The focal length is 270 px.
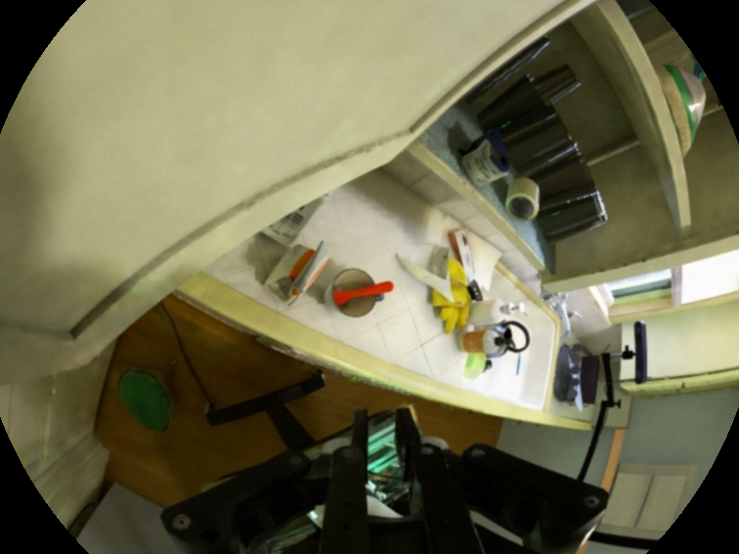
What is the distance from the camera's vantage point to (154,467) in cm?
86.7

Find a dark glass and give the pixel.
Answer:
(564,172)

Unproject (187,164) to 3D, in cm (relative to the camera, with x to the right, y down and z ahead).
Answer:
(-7.0, -4.3, 8.2)

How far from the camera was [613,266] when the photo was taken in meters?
0.33

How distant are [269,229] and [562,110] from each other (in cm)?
68.5

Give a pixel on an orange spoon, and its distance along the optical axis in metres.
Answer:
[384,287], 0.543 metres

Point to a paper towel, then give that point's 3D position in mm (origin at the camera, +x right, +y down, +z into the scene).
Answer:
(432, 264), at (183, -37, 772)

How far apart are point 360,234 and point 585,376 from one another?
1553mm

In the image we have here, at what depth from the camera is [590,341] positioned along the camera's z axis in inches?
52.41

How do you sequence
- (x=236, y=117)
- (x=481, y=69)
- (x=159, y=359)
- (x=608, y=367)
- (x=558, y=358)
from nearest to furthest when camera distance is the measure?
1. (x=236, y=117)
2. (x=481, y=69)
3. (x=608, y=367)
4. (x=159, y=359)
5. (x=558, y=358)

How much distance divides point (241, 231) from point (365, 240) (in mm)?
508

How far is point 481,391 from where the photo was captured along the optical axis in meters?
0.84

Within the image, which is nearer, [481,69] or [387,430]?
[481,69]

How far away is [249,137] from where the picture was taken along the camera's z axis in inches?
3.85

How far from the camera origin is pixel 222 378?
3.924 ft

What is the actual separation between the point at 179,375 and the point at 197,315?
338 millimetres

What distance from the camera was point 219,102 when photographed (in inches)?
2.56

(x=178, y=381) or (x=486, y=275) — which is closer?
(x=486, y=275)

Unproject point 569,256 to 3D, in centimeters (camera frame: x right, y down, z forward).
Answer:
(41.4, -4.2, 45.6)

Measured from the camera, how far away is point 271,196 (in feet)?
0.55
